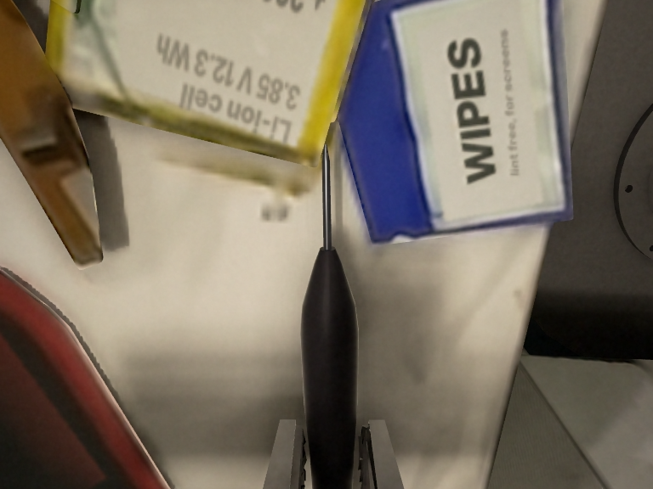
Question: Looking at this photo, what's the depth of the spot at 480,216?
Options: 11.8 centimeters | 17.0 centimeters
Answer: 11.8 centimeters

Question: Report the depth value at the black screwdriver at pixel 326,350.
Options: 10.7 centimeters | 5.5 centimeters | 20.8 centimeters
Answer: 10.7 centimeters

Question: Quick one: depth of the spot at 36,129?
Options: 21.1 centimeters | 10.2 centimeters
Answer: 10.2 centimeters

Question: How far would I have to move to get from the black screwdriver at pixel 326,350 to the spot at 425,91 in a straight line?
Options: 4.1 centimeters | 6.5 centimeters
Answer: 6.5 centimeters

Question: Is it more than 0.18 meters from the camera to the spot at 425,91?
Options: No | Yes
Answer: No

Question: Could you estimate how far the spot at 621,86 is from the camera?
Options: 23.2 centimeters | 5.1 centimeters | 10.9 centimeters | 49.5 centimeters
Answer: 49.5 centimeters

